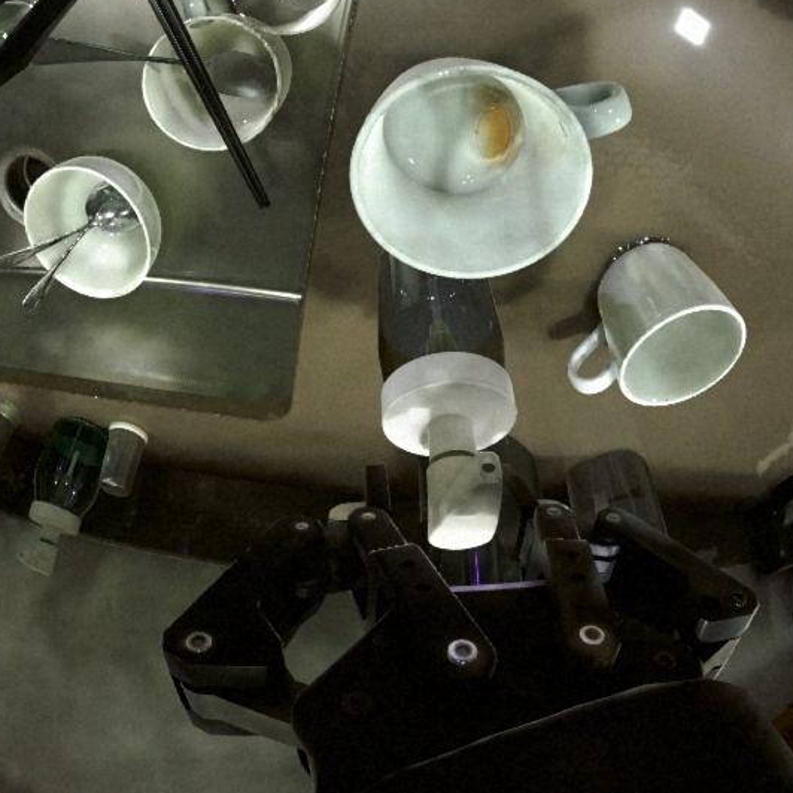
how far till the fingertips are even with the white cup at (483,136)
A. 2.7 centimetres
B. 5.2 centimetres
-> B
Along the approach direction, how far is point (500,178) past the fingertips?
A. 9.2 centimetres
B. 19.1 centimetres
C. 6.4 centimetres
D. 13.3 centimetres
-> C
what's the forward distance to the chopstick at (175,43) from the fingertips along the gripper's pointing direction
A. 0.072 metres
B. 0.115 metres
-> B
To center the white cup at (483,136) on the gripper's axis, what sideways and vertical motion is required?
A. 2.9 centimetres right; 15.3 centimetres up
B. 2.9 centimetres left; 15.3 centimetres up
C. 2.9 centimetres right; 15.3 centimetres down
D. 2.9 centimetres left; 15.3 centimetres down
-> A
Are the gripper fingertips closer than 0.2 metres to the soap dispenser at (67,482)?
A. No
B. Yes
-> A
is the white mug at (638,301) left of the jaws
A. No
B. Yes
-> A
